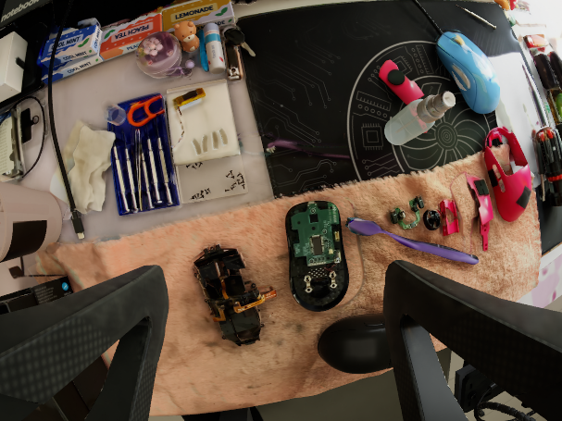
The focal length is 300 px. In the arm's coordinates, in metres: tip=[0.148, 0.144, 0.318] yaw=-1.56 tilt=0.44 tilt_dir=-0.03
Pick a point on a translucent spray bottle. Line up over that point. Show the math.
Translucent spray bottle: pixel (404, 124)
Spot straight below the gripper: (266, 227)
Gap right in the image: about 0.125 m
Gap up in the image: about 0.095 m
Image right, in the arm's axes = (cos(yaw), sin(yaw)) = (cos(-1.56), sin(-1.56)) = (0.011, -1.000)
Image up, in the arm's axes = (-sin(yaw), cos(yaw)) = (1.000, 0.011)
Move = gap right * image right + gap up * image up = 0.125 * (0.011, -1.000) + 0.095 * (1.000, 0.011) = (0.096, -0.124) m
New position = tip + move = (0.148, 0.144) + (0.096, -0.124) = (0.244, 0.020) m
Distance to move = sqrt(0.096^2 + (-0.124)^2) = 0.157 m
Already lined up (within 0.02 m)? 0.157 >= 0.02, so no
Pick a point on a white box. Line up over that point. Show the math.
White box: pixel (0, 60)
Spot straight below the gripper: (266, 227)
Gap right in the image: about -0.329 m
Gap up in the image: about 0.189 m
Image right, in the arm's axes = (cos(yaw), sin(yaw)) = (cos(-1.56), sin(-1.56)) = (0.011, -1.000)
Image up, in the arm's axes = (-sin(yaw), cos(yaw)) = (1.000, 0.011)
Move = gap right * image right + gap up * image up = -0.329 * (0.011, -1.000) + 0.189 * (1.000, 0.011) = (0.185, 0.331) m
New position = tip + move = (0.148, 0.144) + (0.185, 0.331) = (0.333, 0.475) m
Distance to move = sqrt(0.185^2 + 0.331^2) = 0.379 m
Already lined up (within 0.02 m)? 0.379 >= 0.02, so no
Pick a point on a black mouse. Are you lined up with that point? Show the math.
Black mouse: pixel (345, 352)
Spot straight below the gripper: (266, 227)
Gap right in the image: about 0.075 m
Gap up in the image: about -0.121 m
Image right, in the arm's axes = (cos(yaw), sin(yaw)) = (cos(-1.56), sin(-1.56)) = (0.011, -1.000)
Image up, in the arm's axes = (-sin(yaw), cos(yaw)) = (1.000, 0.011)
Move = gap right * image right + gap up * image up = 0.075 * (0.011, -1.000) + (-0.121) * (1.000, 0.011) = (-0.120, -0.076) m
New position = tip + move = (0.148, 0.144) + (-0.120, -0.076) = (0.028, 0.068) m
Distance to move = sqrt((-0.120)^2 + (-0.076)^2) = 0.142 m
Lined up (within 0.02 m)? 0.142 >= 0.02, so no
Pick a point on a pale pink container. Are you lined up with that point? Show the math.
Pale pink container: pixel (28, 227)
Spot straight below the gripper: (266, 227)
Gap right in the image: about -0.234 m
Gap up in the image: about -0.004 m
Image right, in the arm's axes = (cos(yaw), sin(yaw)) = (cos(-1.56), sin(-1.56)) = (0.011, -1.000)
Image up, in the arm's axes = (-sin(yaw), cos(yaw)) = (1.000, 0.011)
Move = gap right * image right + gap up * image up = -0.234 * (0.011, -1.000) + (-0.004) * (1.000, 0.011) = (-0.007, 0.234) m
New position = tip + move = (0.148, 0.144) + (-0.007, 0.234) = (0.141, 0.378) m
Distance to move = sqrt((-0.007)^2 + 0.234^2) = 0.234 m
Lined up (within 0.02 m)? 0.234 >= 0.02, so no
